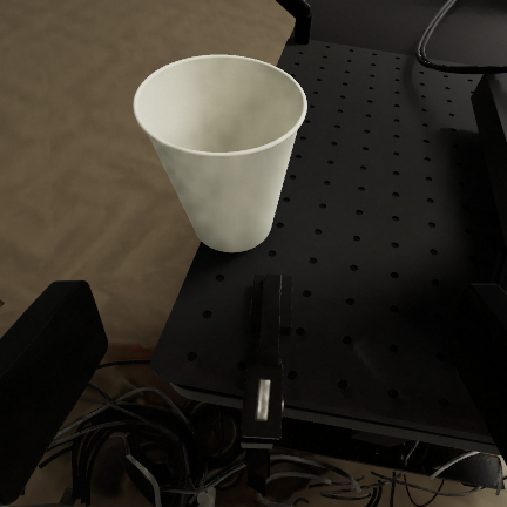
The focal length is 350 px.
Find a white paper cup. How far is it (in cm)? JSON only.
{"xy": [201, 121], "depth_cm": 23.6}
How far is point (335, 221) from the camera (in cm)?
28.2
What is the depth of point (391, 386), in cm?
20.9
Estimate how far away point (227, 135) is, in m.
0.250
